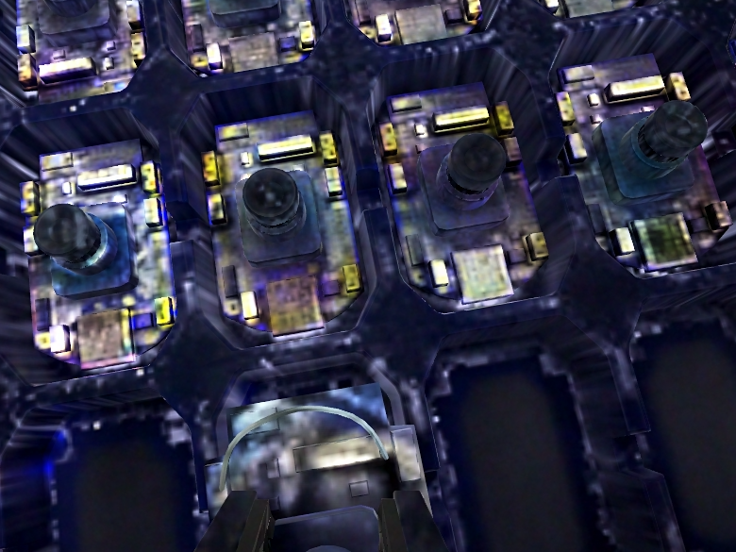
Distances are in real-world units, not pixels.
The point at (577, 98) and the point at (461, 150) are 2.1 inches apart.
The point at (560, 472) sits 5.8 inches from the camera.
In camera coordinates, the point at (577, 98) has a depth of 6.6 inches.
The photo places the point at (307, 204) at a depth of 6.0 inches.
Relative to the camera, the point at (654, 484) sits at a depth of 5.2 inches.
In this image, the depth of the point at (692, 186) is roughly 6.4 inches.
